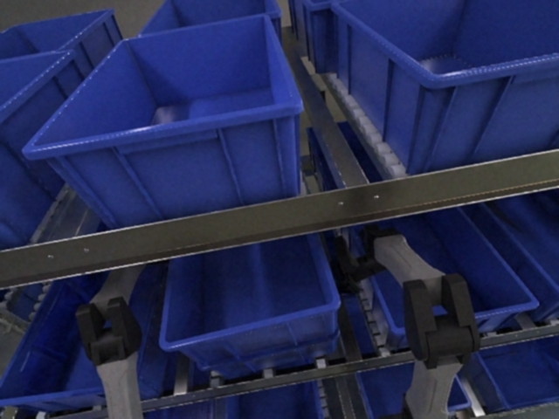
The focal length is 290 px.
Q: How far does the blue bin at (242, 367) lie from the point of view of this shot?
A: 79.9cm.
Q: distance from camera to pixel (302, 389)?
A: 128.5cm.
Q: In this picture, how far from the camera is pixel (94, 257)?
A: 50.8cm.
